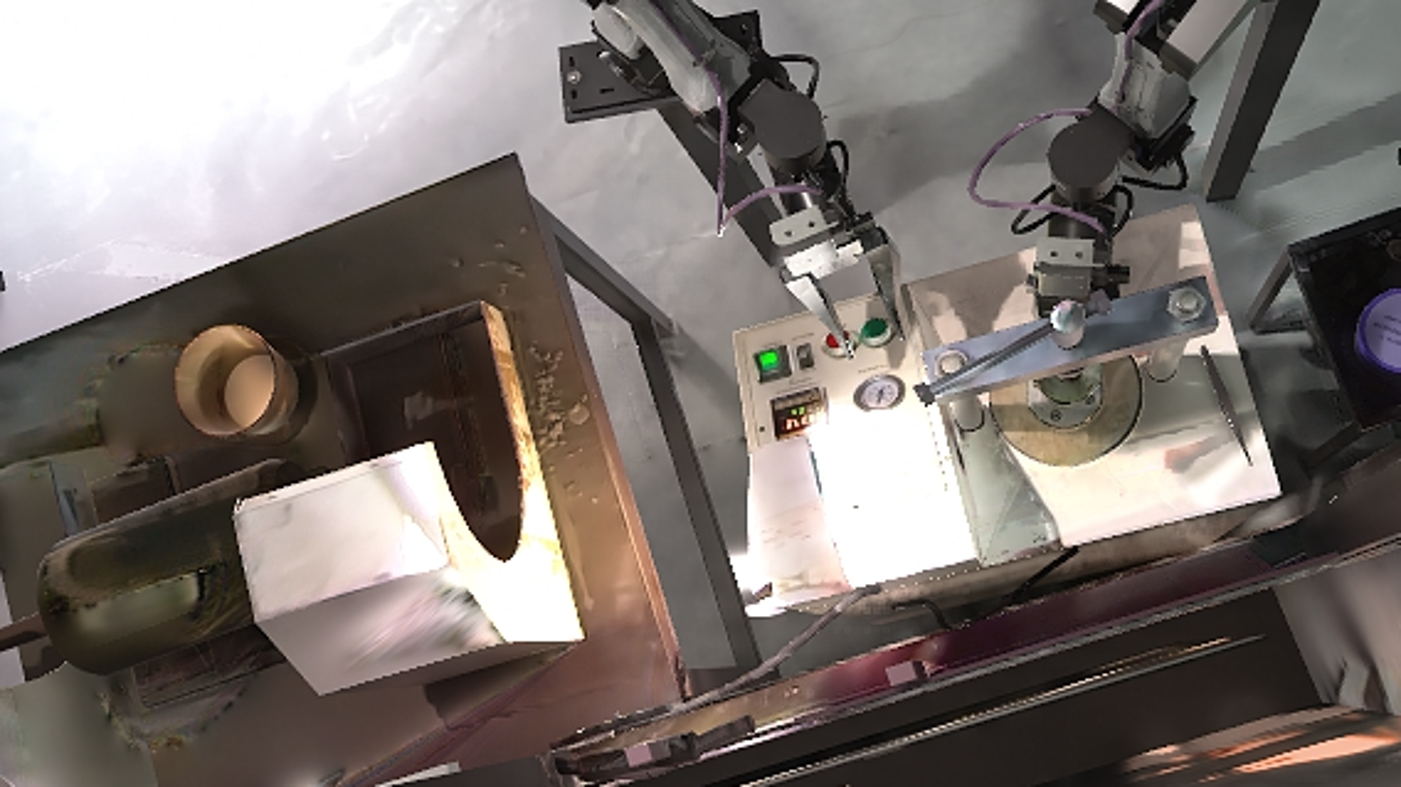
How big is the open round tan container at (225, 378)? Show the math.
Actual span ≈ 13.2 cm
Opposite edges: (172, 381), (298, 381)
Span in the image = 298 - 172 = 126 px
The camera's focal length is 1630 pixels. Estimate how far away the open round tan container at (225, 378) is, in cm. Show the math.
Distance = focal length · actual span / span in the image = 1630 · 13.2 / 126 = 170.8 cm
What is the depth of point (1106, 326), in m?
1.26
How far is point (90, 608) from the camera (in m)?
1.62
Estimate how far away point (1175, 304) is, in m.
1.24
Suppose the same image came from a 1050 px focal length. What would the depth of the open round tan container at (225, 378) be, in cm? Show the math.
Distance = focal length · actual span / span in the image = 1050 · 13.2 / 126 = 110.0 cm
